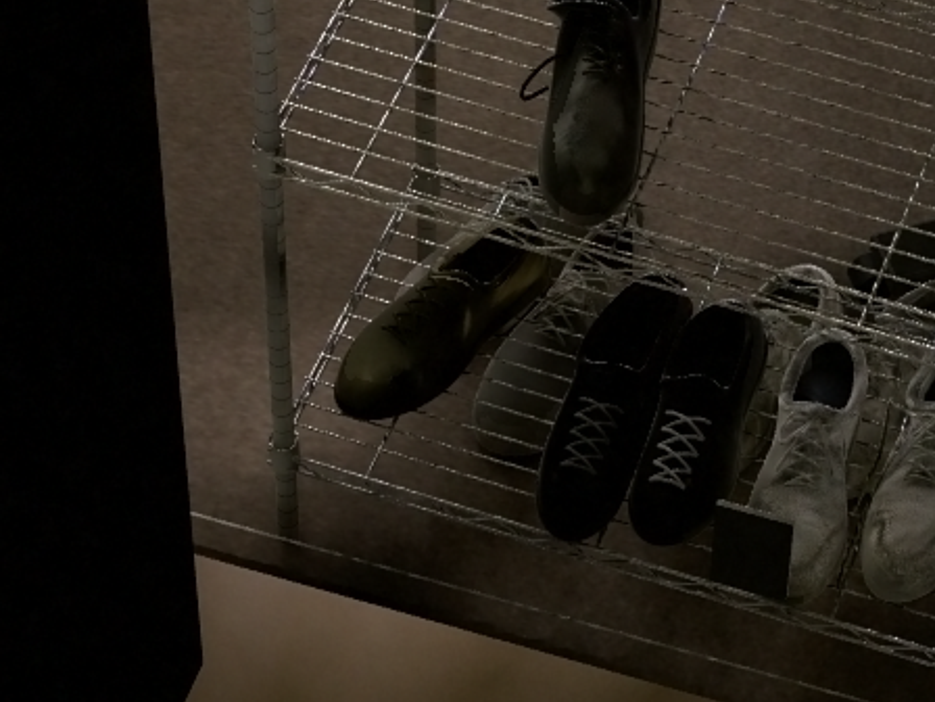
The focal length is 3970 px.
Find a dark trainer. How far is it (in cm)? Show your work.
Pixel: (673, 458)
Endpoints: (655, 416), (742, 441)
Span in the image = √((742 - 655)² + (441 - 416)²) = 91 px
Physical span ≈ 9.4 cm
Depth = focal length × physical span / span in the image = 3970 × 9.4 / 91 = 410.1 cm
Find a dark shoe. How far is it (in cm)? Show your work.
Pixel: (460, 322)
Endpoints: (404, 292), (471, 360)
Span in the image = √((471 - 404)² + (360 - 292)²) = 95 px
Physical span ≈ 9.9 cm
Depth = focal length × physical span / span in the image = 3970 × 9.9 / 95 = 413.7 cm
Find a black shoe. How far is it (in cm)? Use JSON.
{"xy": [600, 65], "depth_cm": 357.7}
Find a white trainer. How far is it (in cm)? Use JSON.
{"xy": [927, 494], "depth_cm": 384.2}
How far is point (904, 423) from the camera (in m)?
3.992
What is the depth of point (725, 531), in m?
3.721
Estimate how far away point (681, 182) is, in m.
4.393
